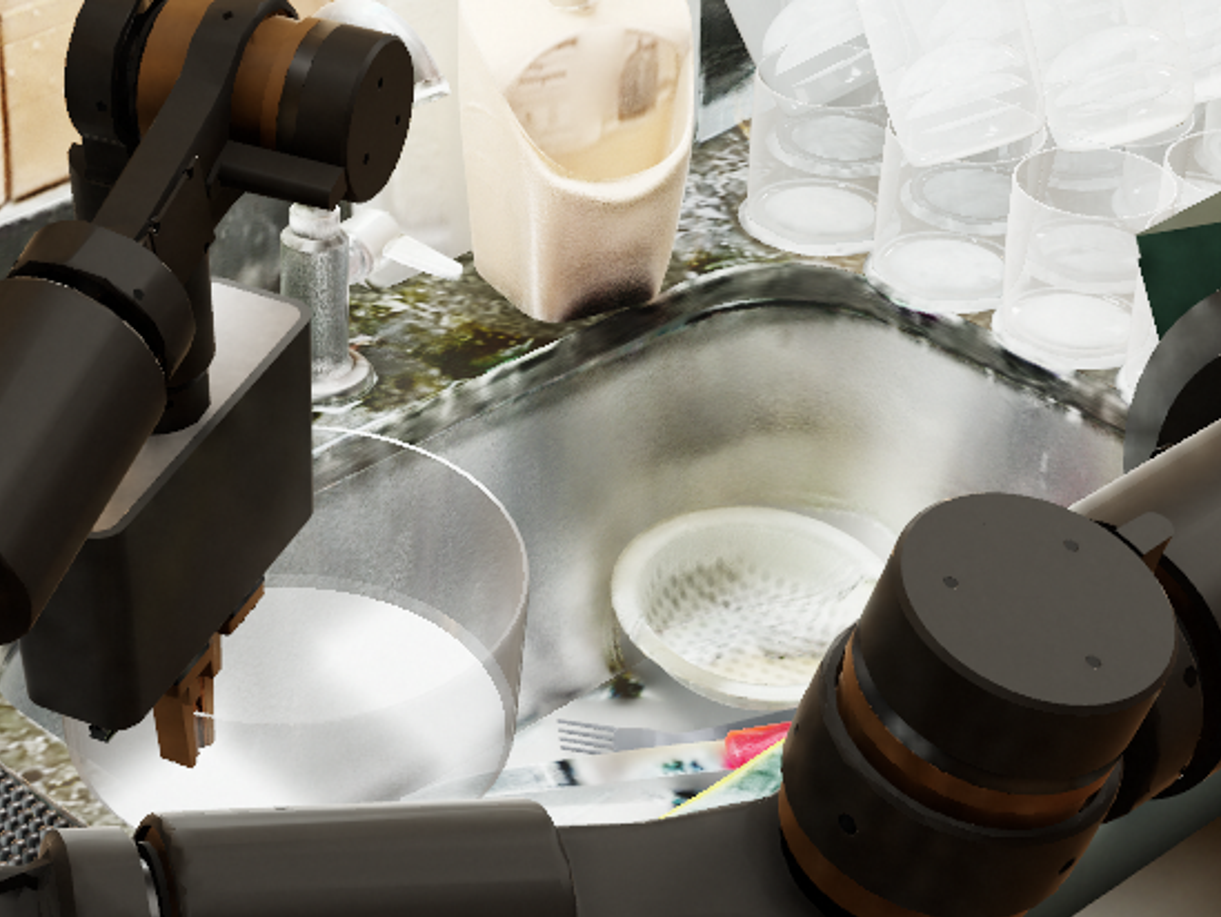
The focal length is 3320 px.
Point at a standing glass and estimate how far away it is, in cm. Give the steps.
Pixel: (1088, 223)
Edge pixels: (1058, 366), (1102, 147)
Apparent span = sqrt((1102 - 1058)^2 + (366 - 147)^2) = 223 px
Real span ≈ 11.5 cm
Depth = focal length * real span / apparent span = 3320 * 11.5 / 223 = 171.2 cm
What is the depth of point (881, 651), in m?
0.924
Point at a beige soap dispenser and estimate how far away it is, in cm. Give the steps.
Pixel: (621, 112)
Edge pixels: (464, 161), (689, 161)
Apparent span = 689 - 464 = 225 px
Real span ≈ 11.1 cm
Depth = focal length * real span / apparent span = 3320 * 11.1 / 225 = 163.8 cm
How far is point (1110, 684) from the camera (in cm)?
90.7
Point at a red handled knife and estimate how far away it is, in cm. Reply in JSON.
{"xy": [715, 751], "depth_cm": 167.8}
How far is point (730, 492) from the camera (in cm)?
180.2
